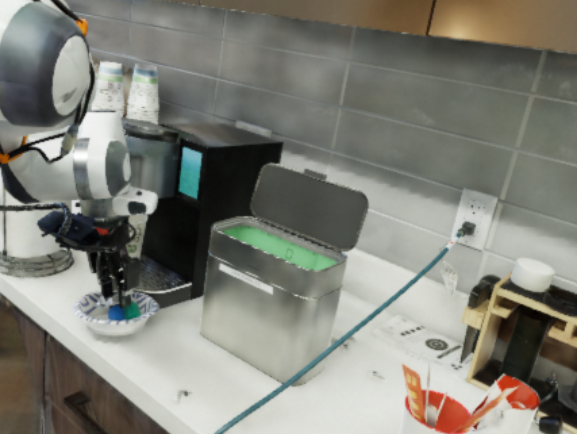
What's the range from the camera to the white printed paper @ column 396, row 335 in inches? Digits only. 45.0
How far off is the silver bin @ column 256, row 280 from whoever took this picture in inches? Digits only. 36.3
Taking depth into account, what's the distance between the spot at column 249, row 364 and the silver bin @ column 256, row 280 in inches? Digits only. 6.3
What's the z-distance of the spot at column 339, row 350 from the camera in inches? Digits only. 41.7
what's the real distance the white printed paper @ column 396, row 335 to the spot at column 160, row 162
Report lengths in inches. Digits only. 23.4
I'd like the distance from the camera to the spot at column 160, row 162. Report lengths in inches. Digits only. 42.4
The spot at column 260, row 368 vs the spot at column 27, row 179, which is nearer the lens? spot at column 27, row 179
